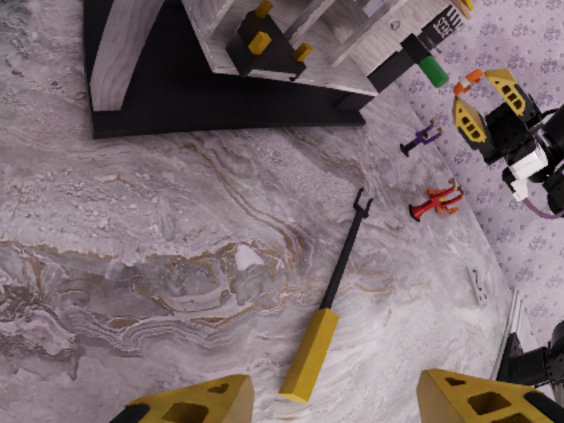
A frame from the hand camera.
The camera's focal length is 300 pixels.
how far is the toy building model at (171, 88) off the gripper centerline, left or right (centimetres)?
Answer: left by 12.3 centimetres
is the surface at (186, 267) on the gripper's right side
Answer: no
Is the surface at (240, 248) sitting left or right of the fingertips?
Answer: left
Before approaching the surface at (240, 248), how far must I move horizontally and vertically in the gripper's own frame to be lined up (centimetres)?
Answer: left by 5.9 centimetres / down by 1.0 centimetres
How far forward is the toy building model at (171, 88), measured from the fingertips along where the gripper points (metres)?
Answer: 0.156 metres
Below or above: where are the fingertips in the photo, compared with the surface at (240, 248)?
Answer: below
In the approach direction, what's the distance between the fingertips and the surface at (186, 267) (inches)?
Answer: 3.0 inches
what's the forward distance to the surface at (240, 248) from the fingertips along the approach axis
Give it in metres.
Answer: 0.111 metres
